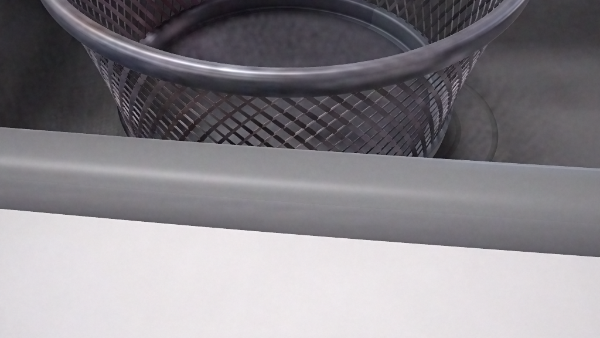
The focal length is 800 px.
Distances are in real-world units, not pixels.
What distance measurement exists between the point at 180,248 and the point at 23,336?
2.4 cm

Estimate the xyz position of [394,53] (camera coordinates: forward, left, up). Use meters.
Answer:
(0.218, -0.026, 0.032)

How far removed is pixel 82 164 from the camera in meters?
0.116

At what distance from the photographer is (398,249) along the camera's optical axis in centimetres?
11.1

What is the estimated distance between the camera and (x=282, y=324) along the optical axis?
0.338 ft

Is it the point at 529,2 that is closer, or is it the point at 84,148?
the point at 84,148

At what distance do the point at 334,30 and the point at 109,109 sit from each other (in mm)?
69

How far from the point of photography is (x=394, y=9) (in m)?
0.262

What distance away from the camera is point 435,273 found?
0.108m

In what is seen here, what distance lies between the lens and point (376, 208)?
0.361ft

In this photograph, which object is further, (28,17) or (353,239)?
(28,17)

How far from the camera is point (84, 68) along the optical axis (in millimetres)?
240

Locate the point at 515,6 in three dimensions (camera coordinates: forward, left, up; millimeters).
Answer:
(148, -40, 30)

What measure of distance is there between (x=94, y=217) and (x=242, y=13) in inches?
4.95

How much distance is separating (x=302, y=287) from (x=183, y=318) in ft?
0.053

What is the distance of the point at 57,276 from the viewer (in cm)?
11.0

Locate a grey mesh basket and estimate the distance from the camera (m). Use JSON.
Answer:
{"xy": [347, 82], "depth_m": 0.135}

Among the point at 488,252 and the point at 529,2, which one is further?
the point at 529,2
